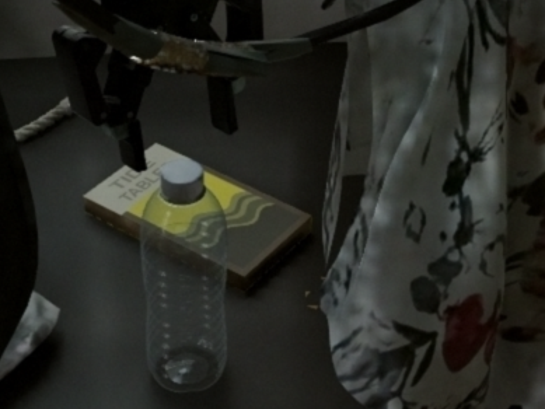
- How far off is the white patterned cloth seen at x=530, y=115 from whoever took this picture (centimetres)?
= 72.2
- please estimate depth for the water bottle seen at x=171, y=266
(in centimetres)
= 87.7
- Estimate how far the white patterned cloth seen at x=530, y=115 lies from pixel x=526, y=93 in the physical scene. (in centimetres)
= 1.4
- What's the distance to pixel x=107, y=388 from the camera position (centimetres)?
= 96.7
- nearer the camera? pixel x=275, y=385 or pixel x=526, y=93
= pixel x=526, y=93
- Depth of pixel x=45, y=271 from the viewer (centimetres)?
= 107.0
